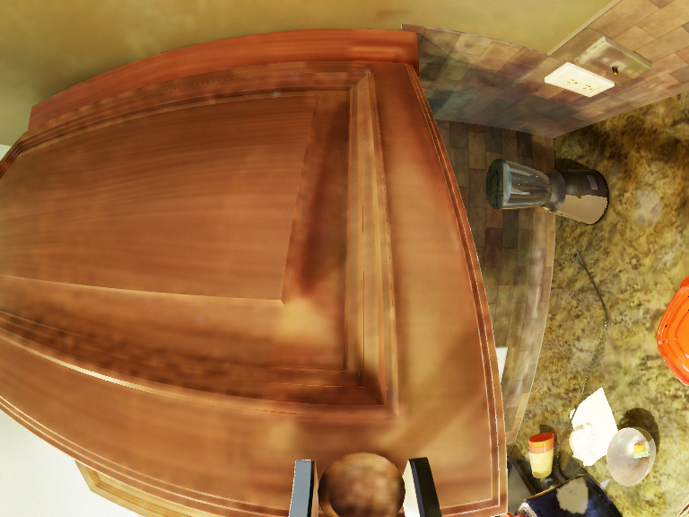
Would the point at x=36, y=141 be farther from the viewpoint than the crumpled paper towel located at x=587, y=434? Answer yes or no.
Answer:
no
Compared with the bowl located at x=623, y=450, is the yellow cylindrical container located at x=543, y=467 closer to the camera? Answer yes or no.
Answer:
no
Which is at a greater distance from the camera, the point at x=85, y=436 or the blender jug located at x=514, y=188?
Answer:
the blender jug located at x=514, y=188
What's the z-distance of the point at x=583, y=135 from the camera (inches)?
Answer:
22.1 in
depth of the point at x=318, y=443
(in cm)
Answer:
11.0 cm
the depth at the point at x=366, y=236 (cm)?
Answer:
17.1 cm
